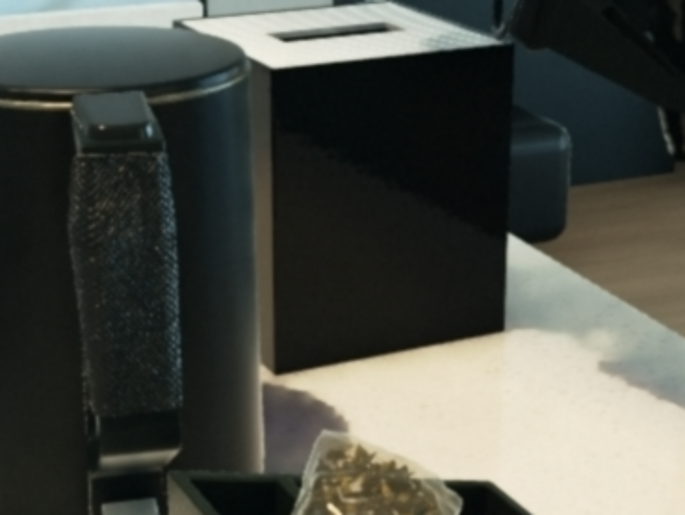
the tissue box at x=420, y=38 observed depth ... 78.6 cm
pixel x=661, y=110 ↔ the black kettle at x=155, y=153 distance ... 23.3 cm
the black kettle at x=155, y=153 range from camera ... 52.5 cm
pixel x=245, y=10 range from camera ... 148.6 cm
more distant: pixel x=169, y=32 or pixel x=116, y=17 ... Pixel x=116, y=17
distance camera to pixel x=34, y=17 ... 139.5 cm
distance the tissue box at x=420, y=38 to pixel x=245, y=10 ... 72.3 cm
